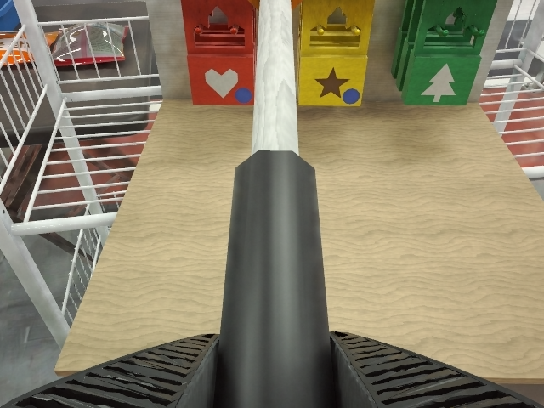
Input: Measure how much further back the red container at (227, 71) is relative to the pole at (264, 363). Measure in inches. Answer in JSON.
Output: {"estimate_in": 13.8}
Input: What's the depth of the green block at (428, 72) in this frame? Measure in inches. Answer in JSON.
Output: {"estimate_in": 17.2}
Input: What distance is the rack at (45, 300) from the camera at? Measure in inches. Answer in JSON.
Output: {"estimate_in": 18.6}
